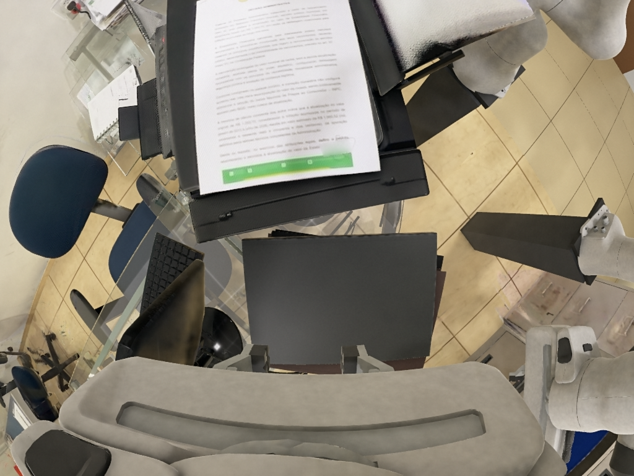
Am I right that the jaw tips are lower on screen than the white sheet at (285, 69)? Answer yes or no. yes
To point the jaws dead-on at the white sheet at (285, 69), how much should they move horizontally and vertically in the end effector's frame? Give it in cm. left: 3.0 and up: 26.4
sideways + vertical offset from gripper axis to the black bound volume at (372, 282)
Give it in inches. right: 3.6 and down: 0.7
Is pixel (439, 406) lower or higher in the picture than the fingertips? lower
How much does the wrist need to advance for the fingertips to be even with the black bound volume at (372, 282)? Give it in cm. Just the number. 24.9
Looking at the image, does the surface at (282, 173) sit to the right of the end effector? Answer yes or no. no
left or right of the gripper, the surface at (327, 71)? right
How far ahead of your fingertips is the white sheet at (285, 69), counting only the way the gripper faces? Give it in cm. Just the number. 15.2
